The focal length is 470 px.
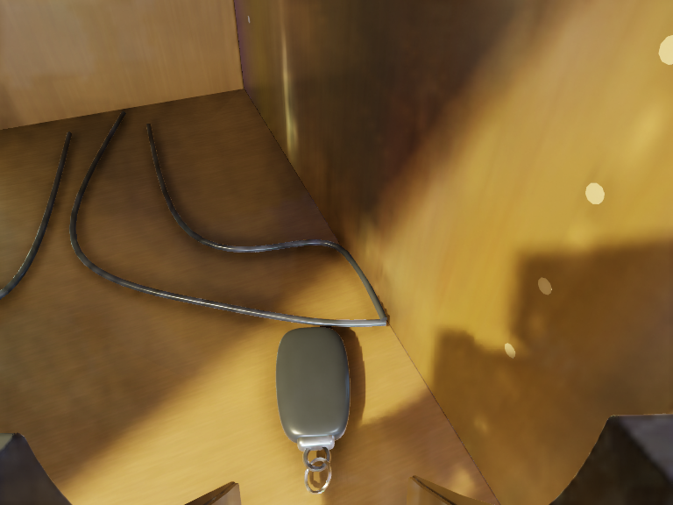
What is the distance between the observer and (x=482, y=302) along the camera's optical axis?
0.521 feet

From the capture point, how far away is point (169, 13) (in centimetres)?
34.8

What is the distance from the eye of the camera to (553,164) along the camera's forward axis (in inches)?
4.50

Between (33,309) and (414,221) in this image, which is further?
(33,309)

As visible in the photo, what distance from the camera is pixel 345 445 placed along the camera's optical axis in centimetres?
19.9

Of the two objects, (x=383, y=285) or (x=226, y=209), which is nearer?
(x=383, y=285)

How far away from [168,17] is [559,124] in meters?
0.33

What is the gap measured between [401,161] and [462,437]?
0.12m

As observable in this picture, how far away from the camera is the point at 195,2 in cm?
34.9

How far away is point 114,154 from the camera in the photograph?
33.7cm

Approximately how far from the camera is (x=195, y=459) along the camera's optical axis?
0.19 metres

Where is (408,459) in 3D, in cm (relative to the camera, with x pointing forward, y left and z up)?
(19.6, -3.0, -8.6)

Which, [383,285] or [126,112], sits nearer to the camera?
[383,285]

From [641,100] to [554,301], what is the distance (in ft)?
0.18

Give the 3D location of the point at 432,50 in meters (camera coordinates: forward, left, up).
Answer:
(0.147, -0.030, 0.063)

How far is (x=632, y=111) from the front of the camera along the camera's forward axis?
92 mm

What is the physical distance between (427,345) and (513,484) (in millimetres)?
61
